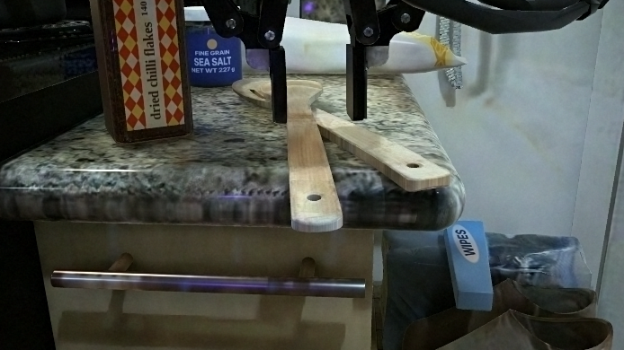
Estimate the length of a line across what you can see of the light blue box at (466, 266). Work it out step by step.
True size: about 4.6 cm
Opposite edges: (449, 269), (488, 263)
Apparent size = sqrt((488 - 449)^2 + (269 - 263)^2) = 39 px
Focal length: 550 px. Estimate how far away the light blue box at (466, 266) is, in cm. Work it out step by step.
Depth = focal length * true size / apparent size = 550 * 4.6 / 39 = 64.9 cm
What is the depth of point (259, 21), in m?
0.266
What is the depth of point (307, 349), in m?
0.390
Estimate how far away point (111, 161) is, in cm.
34.7
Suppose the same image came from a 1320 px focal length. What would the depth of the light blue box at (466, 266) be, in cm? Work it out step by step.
Depth = focal length * true size / apparent size = 1320 * 4.6 / 39 = 155.7 cm
